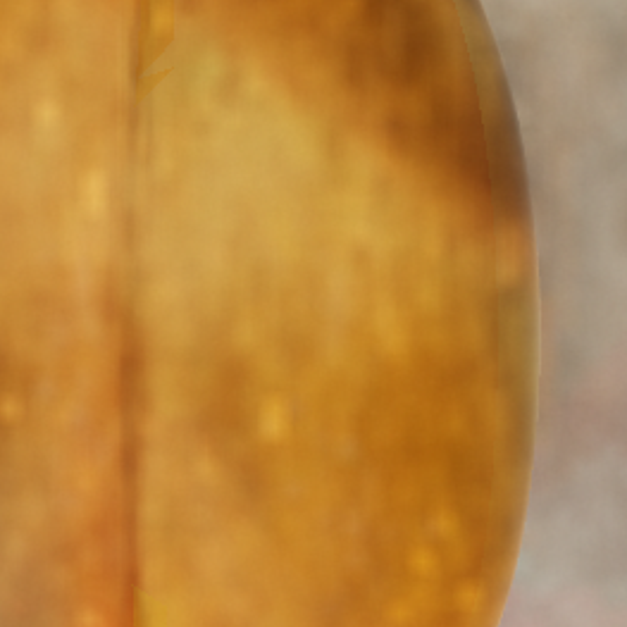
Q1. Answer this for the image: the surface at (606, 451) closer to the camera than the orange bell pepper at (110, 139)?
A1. no

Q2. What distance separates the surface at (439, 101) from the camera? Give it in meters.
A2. Around 0.148 m.

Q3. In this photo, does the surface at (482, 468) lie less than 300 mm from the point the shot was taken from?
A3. yes

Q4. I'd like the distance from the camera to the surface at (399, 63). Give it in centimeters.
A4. Depth: 14.6 cm.

